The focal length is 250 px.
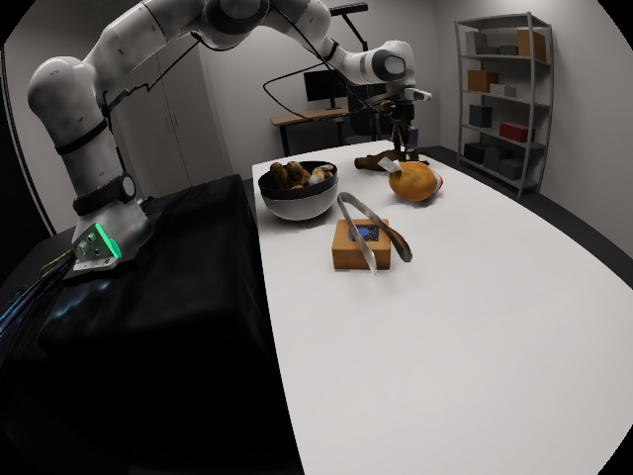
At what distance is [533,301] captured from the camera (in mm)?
265

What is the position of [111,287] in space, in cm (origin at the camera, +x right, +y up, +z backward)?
(-36.6, -8.9, -34.2)

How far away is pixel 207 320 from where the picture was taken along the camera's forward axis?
0.956 ft

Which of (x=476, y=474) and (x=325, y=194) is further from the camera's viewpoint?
(x=325, y=194)

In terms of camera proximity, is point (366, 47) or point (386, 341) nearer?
point (386, 341)

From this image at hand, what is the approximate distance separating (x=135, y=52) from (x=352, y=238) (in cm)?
49.3

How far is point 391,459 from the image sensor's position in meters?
0.161

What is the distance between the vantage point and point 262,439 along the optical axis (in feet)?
2.014

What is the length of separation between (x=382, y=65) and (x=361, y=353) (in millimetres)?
608

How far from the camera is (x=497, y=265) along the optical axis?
0.340m

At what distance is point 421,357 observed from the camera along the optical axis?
248 mm

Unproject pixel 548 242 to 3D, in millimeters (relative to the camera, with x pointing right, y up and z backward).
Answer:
(459, -11, -353)

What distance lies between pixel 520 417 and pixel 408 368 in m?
0.146

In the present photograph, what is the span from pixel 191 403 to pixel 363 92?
81.69 inches

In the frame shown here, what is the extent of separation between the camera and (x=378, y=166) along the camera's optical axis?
2.301 ft

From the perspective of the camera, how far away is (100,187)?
1.052 feet

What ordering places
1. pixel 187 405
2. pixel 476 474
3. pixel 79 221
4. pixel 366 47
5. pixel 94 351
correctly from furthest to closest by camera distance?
pixel 366 47 → pixel 187 405 → pixel 79 221 → pixel 94 351 → pixel 476 474

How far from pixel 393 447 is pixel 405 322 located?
0.157 m

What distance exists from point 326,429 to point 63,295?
0.561m

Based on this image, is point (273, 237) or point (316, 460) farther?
point (273, 237)

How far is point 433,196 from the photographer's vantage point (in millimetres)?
559

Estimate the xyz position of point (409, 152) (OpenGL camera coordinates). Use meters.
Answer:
(0.277, 0.250, -0.687)

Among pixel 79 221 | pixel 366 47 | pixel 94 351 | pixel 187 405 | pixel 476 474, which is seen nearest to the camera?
pixel 476 474
